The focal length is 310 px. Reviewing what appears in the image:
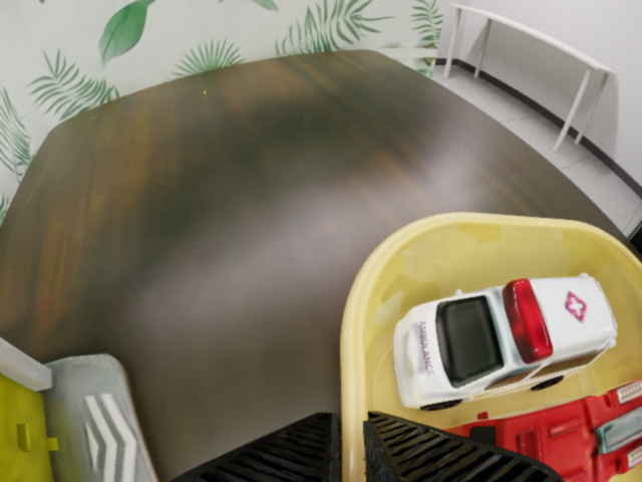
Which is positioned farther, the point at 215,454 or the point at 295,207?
the point at 295,207

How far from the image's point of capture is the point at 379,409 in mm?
119

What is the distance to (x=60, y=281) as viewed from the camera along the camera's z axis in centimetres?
16.1

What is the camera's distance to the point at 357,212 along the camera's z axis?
0.20m

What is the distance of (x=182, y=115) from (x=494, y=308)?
346 millimetres

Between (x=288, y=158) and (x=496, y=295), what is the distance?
0.622 ft

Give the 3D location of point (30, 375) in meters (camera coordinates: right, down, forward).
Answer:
(-0.135, 0.062, 0.087)

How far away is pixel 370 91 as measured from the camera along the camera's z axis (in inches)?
13.44

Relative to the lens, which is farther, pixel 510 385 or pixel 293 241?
pixel 293 241

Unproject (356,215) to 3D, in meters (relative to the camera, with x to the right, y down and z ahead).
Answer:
(0.024, -0.017, 0.203)

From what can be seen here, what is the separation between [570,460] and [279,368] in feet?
0.43

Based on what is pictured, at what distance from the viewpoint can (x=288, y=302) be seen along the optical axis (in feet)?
0.53

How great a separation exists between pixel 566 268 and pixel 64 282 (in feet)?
1.03

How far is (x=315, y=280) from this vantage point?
17.0 centimetres

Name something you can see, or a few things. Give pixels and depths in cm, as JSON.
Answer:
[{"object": "white ambulance", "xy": [473, 366], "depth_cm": 9.9}]

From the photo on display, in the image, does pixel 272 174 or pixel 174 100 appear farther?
pixel 174 100

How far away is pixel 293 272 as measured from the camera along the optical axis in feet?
0.57

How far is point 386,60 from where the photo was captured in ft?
1.44
